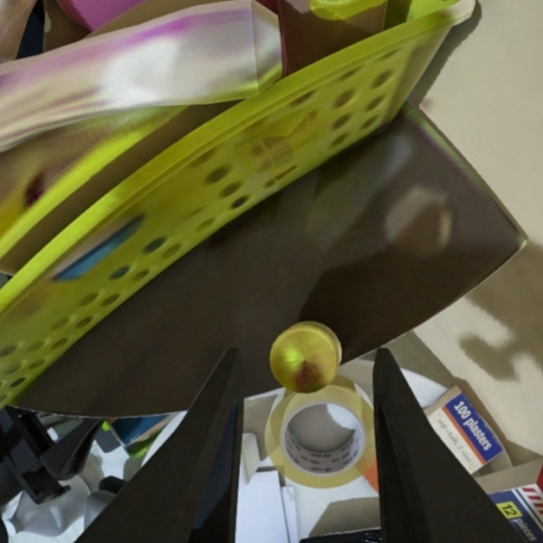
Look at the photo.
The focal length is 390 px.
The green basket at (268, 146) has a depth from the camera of 0.11 meters.
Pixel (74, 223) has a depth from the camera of 0.08 meters.
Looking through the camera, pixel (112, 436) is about 0.82 meters away.
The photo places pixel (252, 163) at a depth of 0.11 meters.
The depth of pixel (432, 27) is 0.08 meters.
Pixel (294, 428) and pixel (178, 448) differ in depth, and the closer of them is pixel (178, 448).
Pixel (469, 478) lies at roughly 0.06 meters from the camera.
